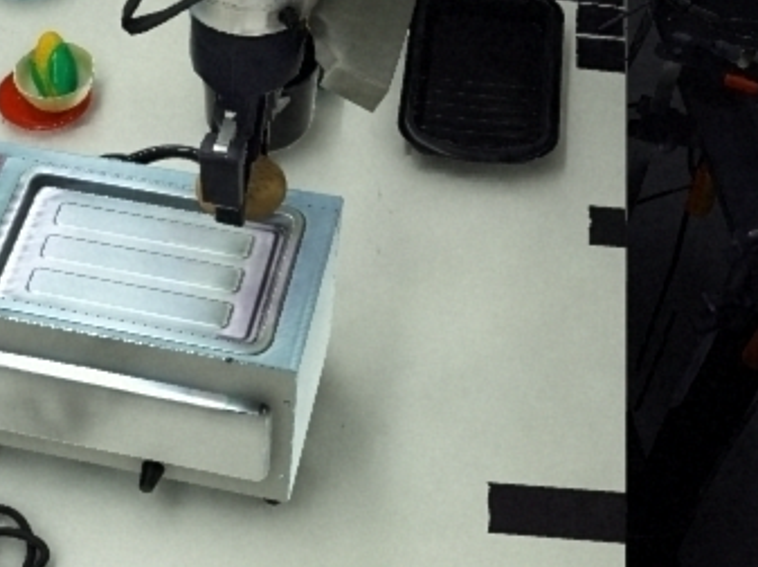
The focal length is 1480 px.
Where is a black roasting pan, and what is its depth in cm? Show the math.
Position in the image: (507, 61)
Opposite edges: (405, 69), (562, 76)
Size in pixels = sqrt((562 - 405)^2 + (76 - 69)^2) = 157 px
Physical size ≈ 15.4 cm
Distance from the camera = focal length * physical size / size in pixels = 1480 * 15.4 / 157 = 145.2 cm
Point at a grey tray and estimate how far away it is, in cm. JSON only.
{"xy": [230, 295], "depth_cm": 110.5}
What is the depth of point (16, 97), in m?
1.503
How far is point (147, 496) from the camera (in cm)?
124.2
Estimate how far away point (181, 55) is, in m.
1.534
